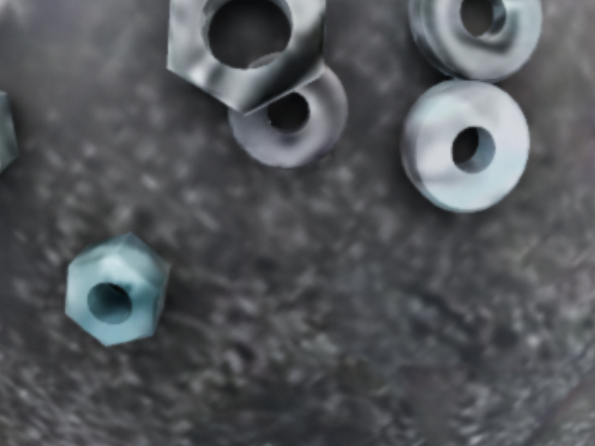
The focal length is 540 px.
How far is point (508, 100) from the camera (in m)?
0.079
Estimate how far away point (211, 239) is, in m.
0.094
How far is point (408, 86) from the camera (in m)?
0.085
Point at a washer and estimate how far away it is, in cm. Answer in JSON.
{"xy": [427, 141], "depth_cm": 8.1}
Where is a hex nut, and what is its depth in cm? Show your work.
Location: (139, 316)
Edges: (85, 329), (153, 250)
Apparent size = √((153 - 85)² + (329 - 250)²) = 104 px
Real size ≈ 1.8 cm
Distance = focal length · real size / apparent size = 540 · 1.8 / 104 = 9.3 cm
